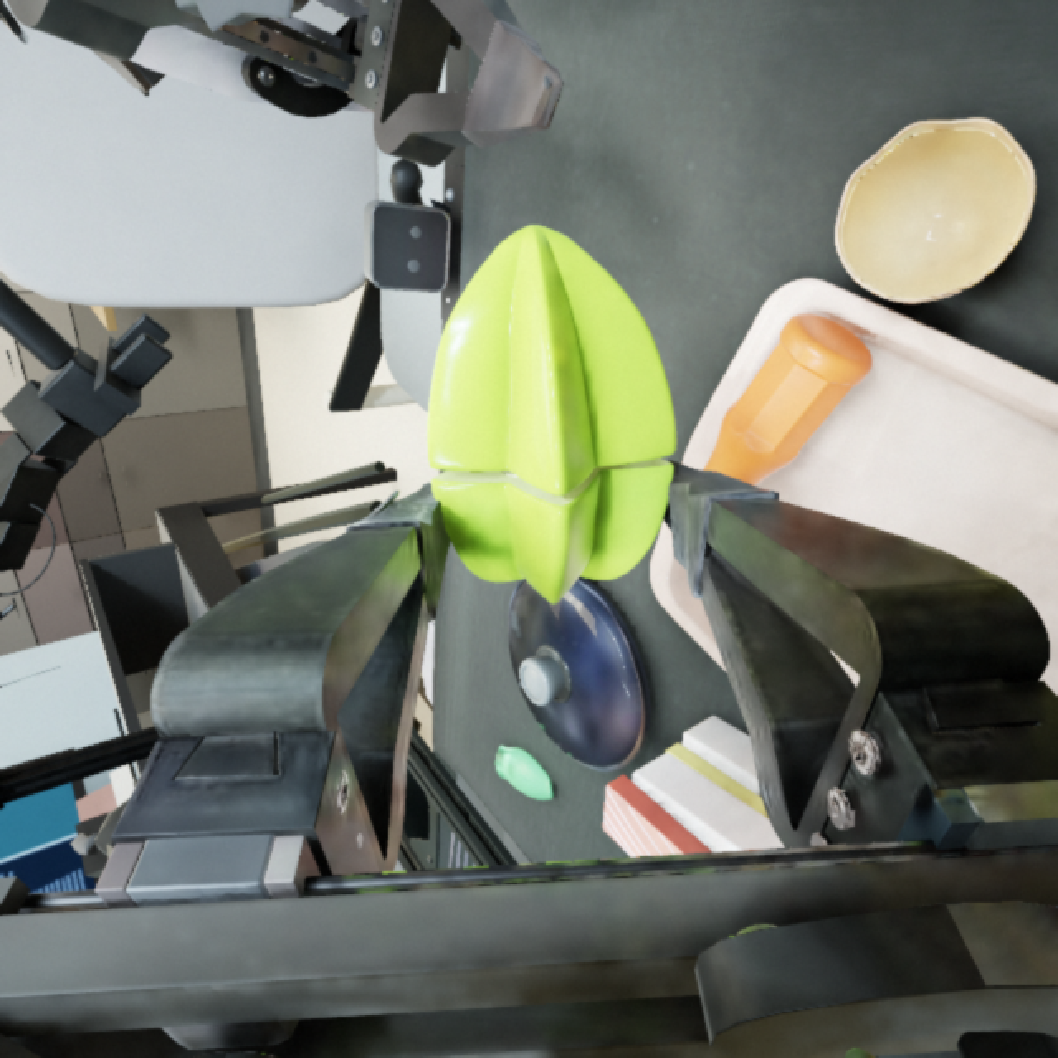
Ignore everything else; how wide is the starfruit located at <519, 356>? 45 millimeters, roughly.
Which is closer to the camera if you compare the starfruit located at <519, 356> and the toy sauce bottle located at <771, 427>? It looks like the starfruit is nearer.
